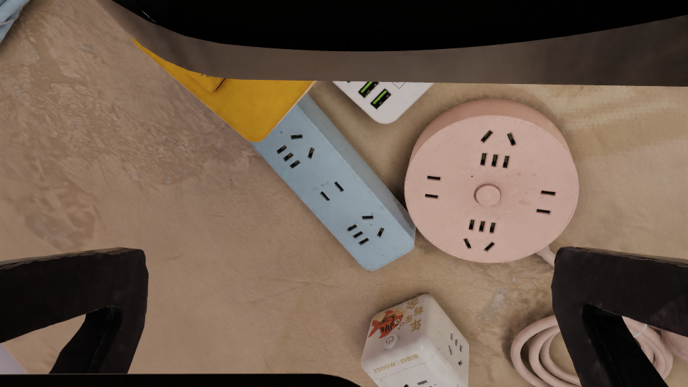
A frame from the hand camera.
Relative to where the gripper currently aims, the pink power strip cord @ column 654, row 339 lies 20 centimetres to the right and 15 centimetres down.
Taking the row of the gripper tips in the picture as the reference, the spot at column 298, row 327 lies below it.
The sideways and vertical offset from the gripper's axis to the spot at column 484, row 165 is 8 centimetres to the right and 3 centimetres down.
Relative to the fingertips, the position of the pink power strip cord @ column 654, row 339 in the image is lower.
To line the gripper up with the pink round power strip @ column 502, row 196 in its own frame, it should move 9 centimetres to the right and 5 centimetres down.
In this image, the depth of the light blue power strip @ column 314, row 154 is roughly 32 centimetres.
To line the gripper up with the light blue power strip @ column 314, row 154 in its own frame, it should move 2 centimetres to the left and 3 centimetres down.
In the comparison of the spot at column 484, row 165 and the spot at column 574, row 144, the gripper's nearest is the spot at column 484, row 165.
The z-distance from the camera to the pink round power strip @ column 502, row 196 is 31 centimetres.
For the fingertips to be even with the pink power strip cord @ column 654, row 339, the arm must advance 19 centimetres.
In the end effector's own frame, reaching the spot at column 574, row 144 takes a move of 14 centimetres to the right, 2 centimetres down and 21 centimetres forward.
